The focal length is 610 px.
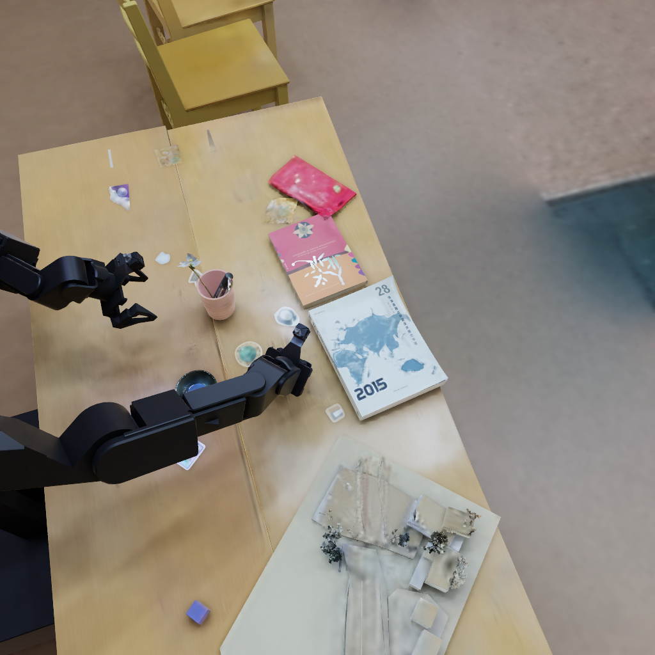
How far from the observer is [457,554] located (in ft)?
3.679

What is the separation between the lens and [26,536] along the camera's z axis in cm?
162.3

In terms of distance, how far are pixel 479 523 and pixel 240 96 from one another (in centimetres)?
165.9

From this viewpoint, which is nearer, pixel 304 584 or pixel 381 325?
pixel 304 584

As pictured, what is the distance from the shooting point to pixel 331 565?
114.5 cm

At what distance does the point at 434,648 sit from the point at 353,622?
14.7 cm

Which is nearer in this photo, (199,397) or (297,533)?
(199,397)

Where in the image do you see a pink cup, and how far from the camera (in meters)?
(223, 306), 1.349 meters

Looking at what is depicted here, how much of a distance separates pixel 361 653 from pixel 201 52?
205.9 cm

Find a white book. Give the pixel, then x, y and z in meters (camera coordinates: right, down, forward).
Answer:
[363, 353], at (0.079, 0.056, 1.329)

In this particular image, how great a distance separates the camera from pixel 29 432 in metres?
0.916

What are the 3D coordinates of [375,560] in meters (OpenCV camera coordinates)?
(0.089, 0.435, 1.143)

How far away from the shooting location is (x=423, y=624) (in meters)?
1.067

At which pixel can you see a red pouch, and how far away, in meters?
[301, 178], 1.598 meters

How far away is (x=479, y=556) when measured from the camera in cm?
115.2

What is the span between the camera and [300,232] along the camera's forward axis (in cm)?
150.4

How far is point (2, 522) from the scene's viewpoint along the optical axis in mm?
1486

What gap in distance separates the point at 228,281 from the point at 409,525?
621mm

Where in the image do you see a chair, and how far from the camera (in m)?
(230, 68), 2.223 m

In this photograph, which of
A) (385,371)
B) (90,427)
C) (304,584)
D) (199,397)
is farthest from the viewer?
(385,371)

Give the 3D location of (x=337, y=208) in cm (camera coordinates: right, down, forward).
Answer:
(2.5, -30.2, 154.9)
